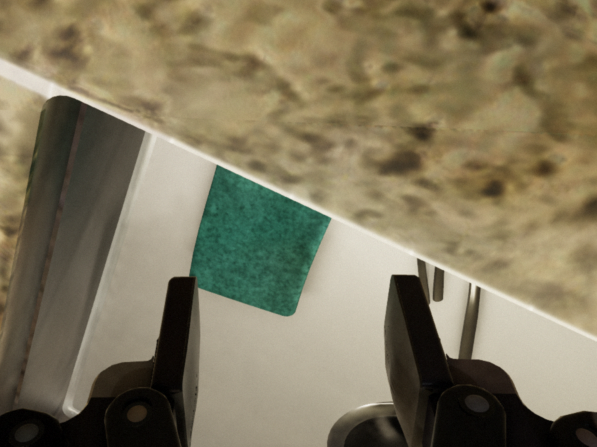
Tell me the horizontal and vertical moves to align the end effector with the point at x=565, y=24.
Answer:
Right: 7 cm and up: 6 cm.
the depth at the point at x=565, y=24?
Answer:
Approximately 16 cm.
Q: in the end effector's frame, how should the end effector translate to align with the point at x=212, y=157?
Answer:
Left: 2 cm and up: 1 cm.
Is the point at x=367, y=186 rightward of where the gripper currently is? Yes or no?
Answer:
Yes.
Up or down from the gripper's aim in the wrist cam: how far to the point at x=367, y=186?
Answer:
Up: 1 cm.
